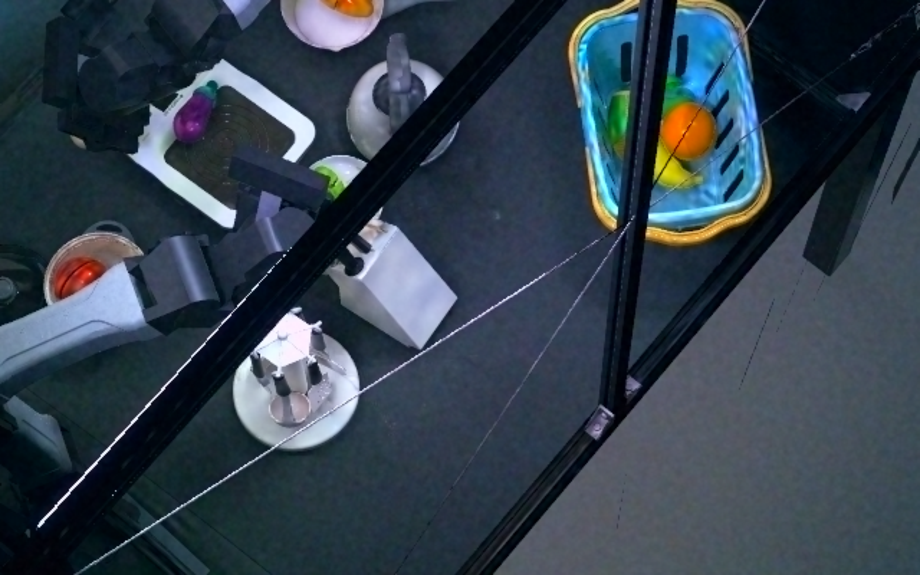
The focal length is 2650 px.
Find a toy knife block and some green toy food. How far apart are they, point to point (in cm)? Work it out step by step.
Toy knife block: at (403, 285), depth ≈ 282.3 cm
Green toy food: at (617, 121), depth ≈ 291.7 cm
Offset across the image ≈ 29.5 cm
Depth offset = 291.7 - 282.3 = 9.4 cm
Total distance = sqrt(offset across the image^2 + depth offset^2) = sqrt(29.5^2 + 9.4^2) = 31.0 cm
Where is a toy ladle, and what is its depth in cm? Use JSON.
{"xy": [286, 403], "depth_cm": 277.3}
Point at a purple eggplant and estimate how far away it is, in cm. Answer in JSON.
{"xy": [187, 124], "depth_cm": 291.2}
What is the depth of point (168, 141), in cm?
294.1
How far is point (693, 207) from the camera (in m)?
2.937
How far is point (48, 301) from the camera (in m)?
2.856
